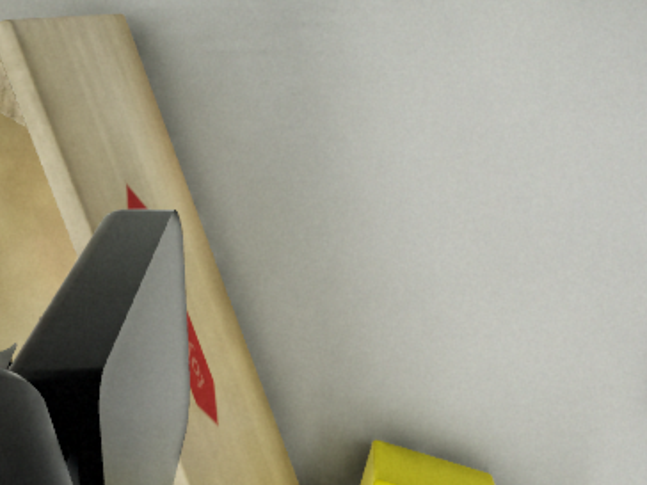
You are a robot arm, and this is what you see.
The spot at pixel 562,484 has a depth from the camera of 25.4 centimetres.
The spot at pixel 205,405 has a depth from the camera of 22.0 centimetres.
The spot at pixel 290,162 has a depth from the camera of 24.6 centimetres.
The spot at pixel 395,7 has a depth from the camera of 23.4 centimetres.
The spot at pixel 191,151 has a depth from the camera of 24.9 centimetres.
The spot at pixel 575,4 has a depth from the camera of 22.8 centimetres.
